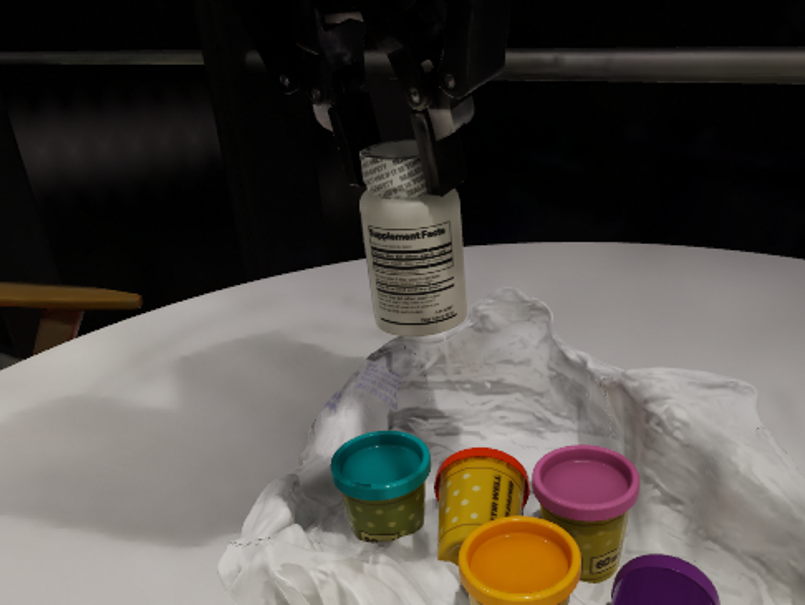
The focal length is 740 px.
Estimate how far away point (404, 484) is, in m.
0.357
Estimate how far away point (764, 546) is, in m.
0.329
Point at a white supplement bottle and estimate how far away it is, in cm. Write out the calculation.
Pixel: (414, 257)
Endpoints: (409, 197), (419, 336)
Size in pixels = sqrt((419 - 409)^2 + (336 - 197)^2) = 139 px
Physical size: about 6.5 cm
Depth = focal length * physical size / size in pixels = 740 * 6.5 / 139 = 34.6 cm
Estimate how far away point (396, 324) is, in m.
0.349
